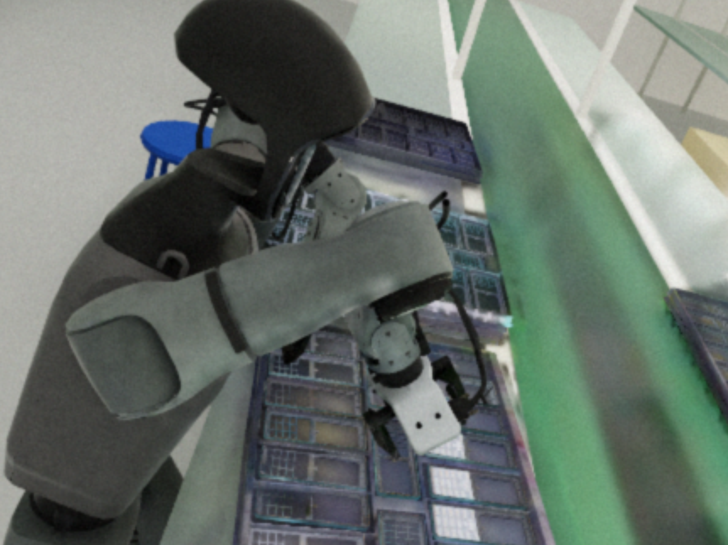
How much distance separates the camera from the spot at 592,198? Tell me briefly.
1.95 m, roughly.
Need the farther of the spot at 428,324 and the spot at 593,309 from the camera. Answer in a sentence.
It would be the spot at 593,309.
From the camera, how far is the spot at 191,132? Tell me briefly.
Roughly 2.38 m from the viewpoint.
Of the spot at 720,368 and the spot at 227,213, which one is farther from the camera? Answer in a sentence.
My answer is the spot at 720,368.
What depth would a depth sensor at the camera report for the spot at 284,334? Answer in a sentence.
The spot at 284,334 sits about 0.45 m away.
how far away is the spot at 284,334 from the spot at 428,324
Tell me briefly.
Close to 0.71 m.
Estimate the distance that separates the spot at 593,309 and the spot at 227,213. Tell me briefly.
Best guess: 1.02 m.
